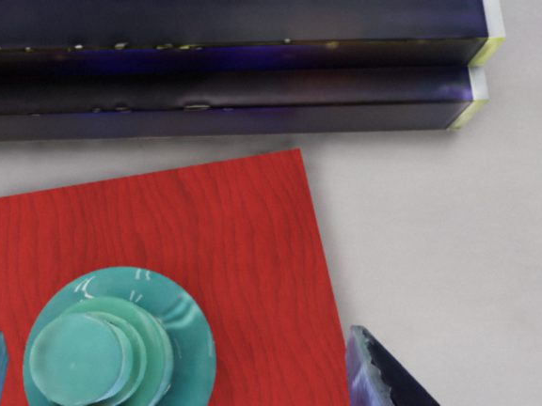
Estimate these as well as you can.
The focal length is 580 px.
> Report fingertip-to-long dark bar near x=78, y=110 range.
5.1 in
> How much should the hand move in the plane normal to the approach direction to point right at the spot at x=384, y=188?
3.2 in to the right and 1.6 in down
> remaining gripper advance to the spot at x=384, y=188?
5.0 in
